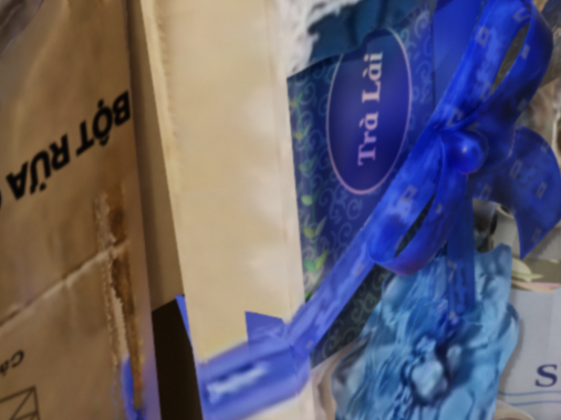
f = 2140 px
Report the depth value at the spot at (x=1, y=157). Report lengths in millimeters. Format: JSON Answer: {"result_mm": 702}
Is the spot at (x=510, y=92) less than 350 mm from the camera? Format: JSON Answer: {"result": false}
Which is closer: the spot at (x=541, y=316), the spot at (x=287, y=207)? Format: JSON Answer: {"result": "spot at (x=287, y=207)"}
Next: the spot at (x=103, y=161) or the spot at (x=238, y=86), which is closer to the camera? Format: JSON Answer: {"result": "spot at (x=238, y=86)"}
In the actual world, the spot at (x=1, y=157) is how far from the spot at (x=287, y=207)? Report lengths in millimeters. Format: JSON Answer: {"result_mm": 105}
